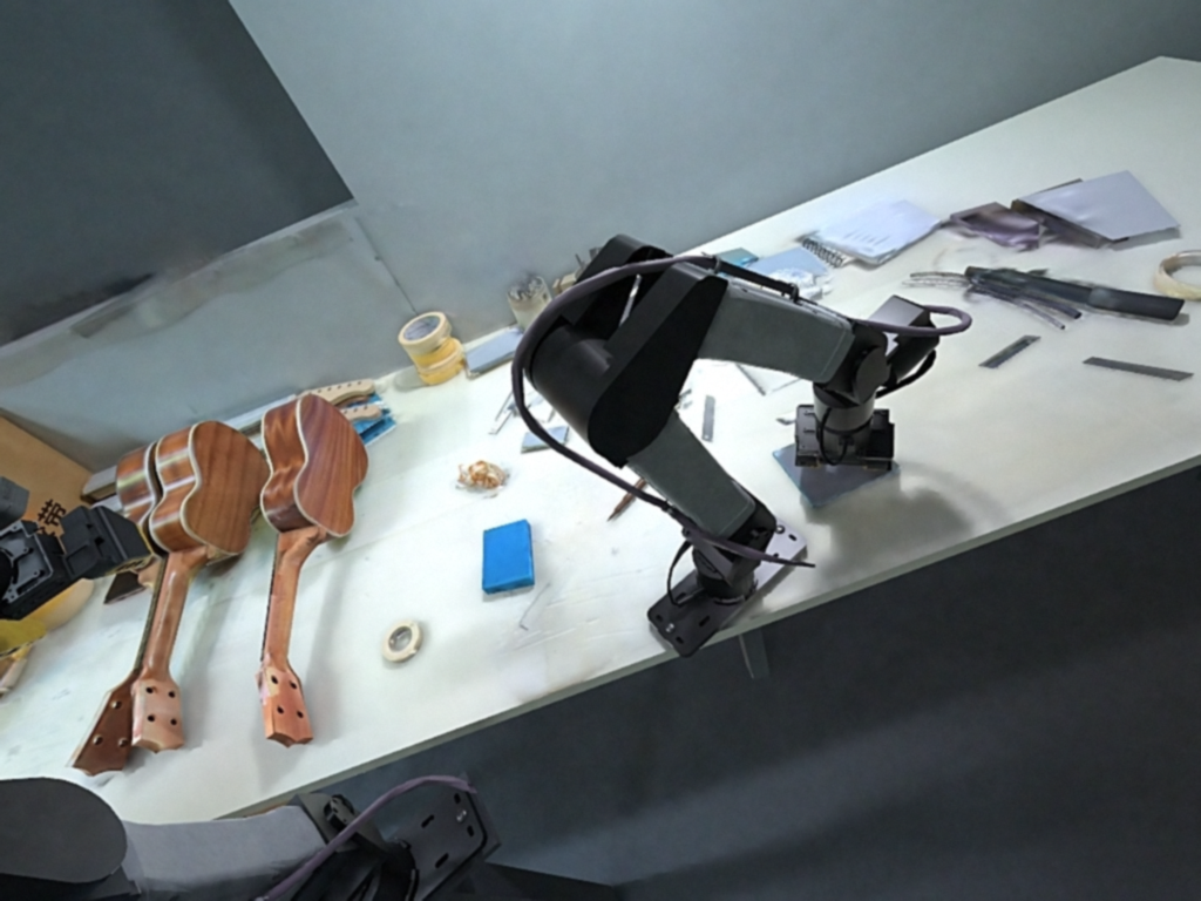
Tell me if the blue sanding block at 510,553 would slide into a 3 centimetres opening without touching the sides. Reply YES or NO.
NO
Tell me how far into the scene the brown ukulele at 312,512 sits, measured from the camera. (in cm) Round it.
79
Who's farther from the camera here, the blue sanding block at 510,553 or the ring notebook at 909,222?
ring notebook
